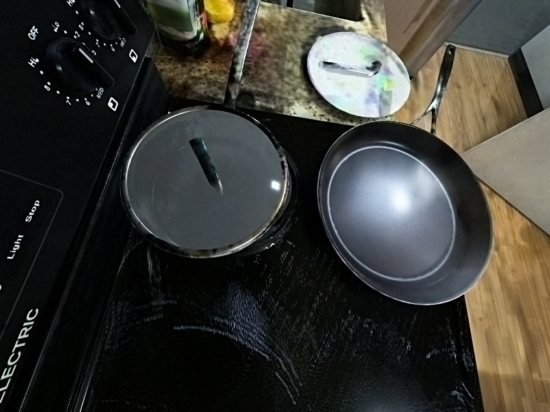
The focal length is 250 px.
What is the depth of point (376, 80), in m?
0.647
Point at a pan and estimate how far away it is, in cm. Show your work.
Position in the image: (420, 220)
Edge pixels: (317, 200), (470, 168)
Size in pixels = sqrt((470 - 317)**2 + (200 - 168)**2) = 156 px
Physical size ~ 29.9 cm
Distance from the camera = focal length * physical size / size in pixels = 250 * 29.9 / 156 = 47.9 cm
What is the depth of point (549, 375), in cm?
132.9
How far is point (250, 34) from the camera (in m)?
0.382
